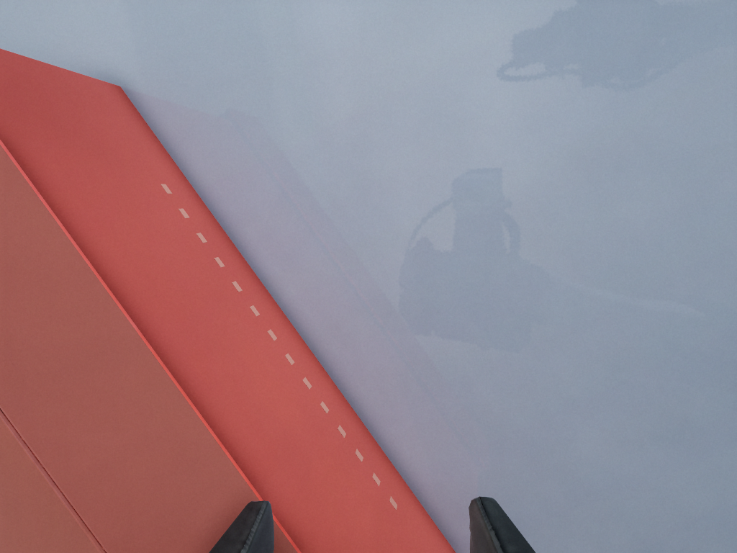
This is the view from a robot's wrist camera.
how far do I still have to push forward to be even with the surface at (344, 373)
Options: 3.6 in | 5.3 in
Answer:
3.6 in
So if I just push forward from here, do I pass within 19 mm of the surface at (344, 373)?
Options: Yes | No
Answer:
No
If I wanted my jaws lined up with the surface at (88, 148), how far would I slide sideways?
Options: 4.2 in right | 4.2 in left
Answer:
4.2 in left
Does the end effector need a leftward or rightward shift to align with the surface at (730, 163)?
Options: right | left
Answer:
right
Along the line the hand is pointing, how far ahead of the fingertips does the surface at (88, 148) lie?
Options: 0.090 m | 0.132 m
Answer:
0.090 m
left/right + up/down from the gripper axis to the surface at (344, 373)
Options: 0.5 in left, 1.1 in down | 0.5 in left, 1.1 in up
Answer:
0.5 in left, 1.1 in down
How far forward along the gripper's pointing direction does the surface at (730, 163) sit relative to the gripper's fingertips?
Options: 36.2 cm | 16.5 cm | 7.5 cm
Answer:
7.5 cm
